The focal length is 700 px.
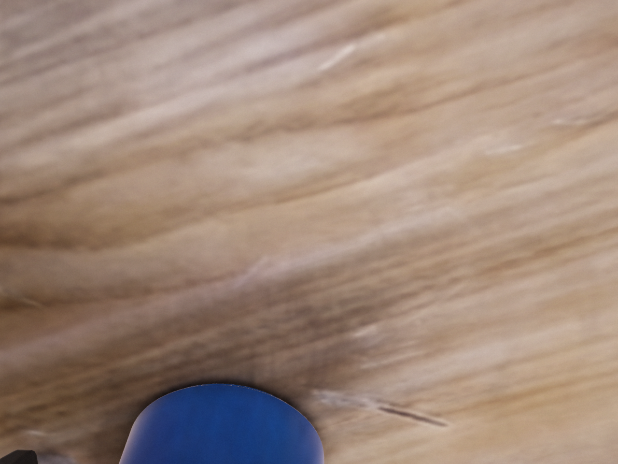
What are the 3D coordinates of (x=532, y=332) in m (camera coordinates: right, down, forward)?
(0.059, 0.027, 0.185)

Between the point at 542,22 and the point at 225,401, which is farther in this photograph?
the point at 225,401

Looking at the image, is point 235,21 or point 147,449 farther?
point 147,449

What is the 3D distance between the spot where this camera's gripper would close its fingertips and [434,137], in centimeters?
8.0

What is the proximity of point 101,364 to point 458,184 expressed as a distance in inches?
4.38

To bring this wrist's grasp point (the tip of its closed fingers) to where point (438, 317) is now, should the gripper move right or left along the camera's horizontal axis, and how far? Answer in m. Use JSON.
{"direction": "right", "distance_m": 0.032}

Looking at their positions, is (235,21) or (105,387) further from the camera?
(105,387)

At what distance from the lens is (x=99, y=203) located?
16.8 centimetres

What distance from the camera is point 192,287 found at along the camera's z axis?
0.181m

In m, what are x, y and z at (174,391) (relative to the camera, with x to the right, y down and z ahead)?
(-0.038, 0.045, 0.197)

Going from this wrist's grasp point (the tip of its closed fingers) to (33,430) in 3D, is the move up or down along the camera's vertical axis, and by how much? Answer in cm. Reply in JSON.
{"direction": "down", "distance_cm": 2.0}

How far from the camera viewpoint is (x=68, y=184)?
0.542 ft

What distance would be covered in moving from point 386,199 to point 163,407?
86 millimetres

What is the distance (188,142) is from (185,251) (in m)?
0.030

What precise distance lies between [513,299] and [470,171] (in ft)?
0.131

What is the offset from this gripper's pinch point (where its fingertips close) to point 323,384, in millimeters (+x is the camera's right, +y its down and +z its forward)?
(2, 3, 88)

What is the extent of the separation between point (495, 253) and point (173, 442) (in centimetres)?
9.4

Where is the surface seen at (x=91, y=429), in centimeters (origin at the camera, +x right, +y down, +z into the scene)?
(-6.6, 6.0, 21.3)

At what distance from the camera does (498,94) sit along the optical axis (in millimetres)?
149

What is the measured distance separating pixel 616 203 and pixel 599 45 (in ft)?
0.129

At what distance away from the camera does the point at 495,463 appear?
0.704 ft

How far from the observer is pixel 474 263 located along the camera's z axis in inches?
6.83

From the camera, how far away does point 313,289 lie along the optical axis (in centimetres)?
18.0

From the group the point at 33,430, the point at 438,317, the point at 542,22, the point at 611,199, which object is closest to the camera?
the point at 542,22

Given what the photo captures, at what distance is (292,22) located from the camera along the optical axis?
142mm

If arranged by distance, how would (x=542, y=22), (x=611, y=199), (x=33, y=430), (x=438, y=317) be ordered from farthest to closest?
(x=33, y=430)
(x=438, y=317)
(x=611, y=199)
(x=542, y=22)

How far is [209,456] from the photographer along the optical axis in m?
0.174
